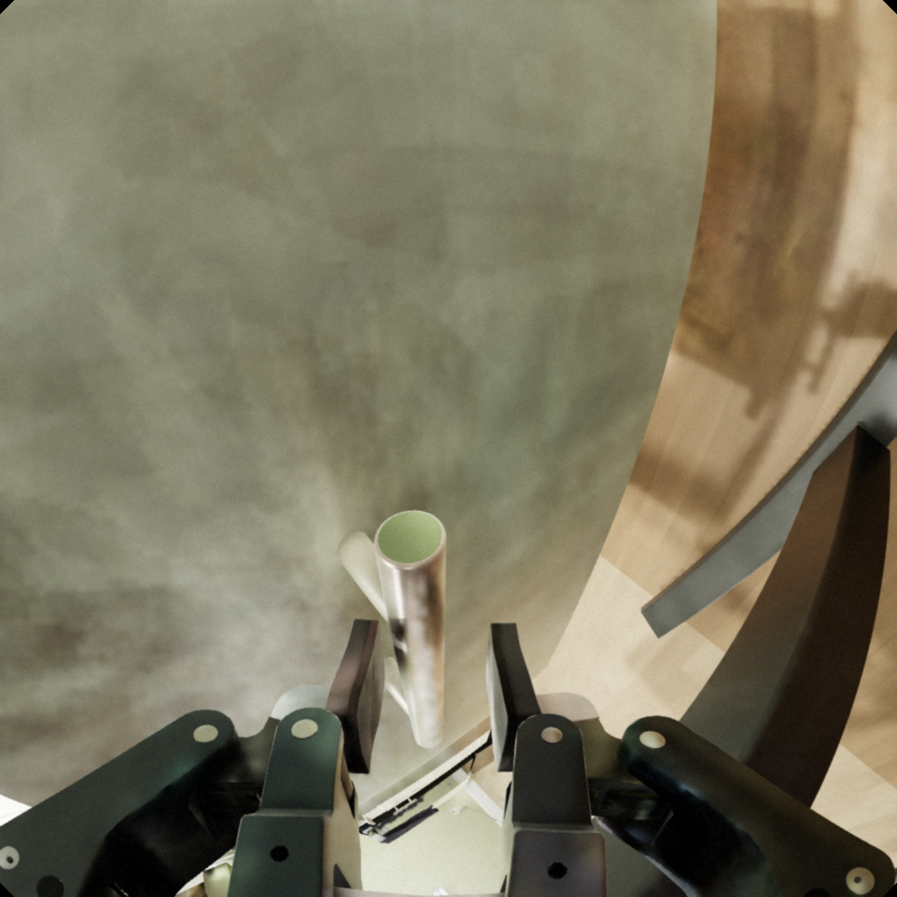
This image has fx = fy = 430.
Input: Where's point x=815, y=609 relative to you, gripper frame, all three ways? Reply in plain English.
Output: 7.8 inches to the right, 1.5 inches down and 1.7 inches forward, gripper frame.
Input: What distance along the pointing axis separates the jaws from point x=476, y=716? Reply in plain English.
Output: Around 6.8 inches to go.
Input: How much should the end effector move right or left, up or down, and forward or back to get to point x=627, y=223? Reply in plain English.
Output: 2.3 inches to the right, 4.8 inches up and 1.0 inches forward, gripper frame.
Input: Tell me whether the hand should shift up or down, as the wrist camera sees it, to point at point x=476, y=716. Reply in plain English.
Output: I'd say down.
Input: Operator check: point x=476, y=716 left or right of TCP? Reply in plain English.
Output: right
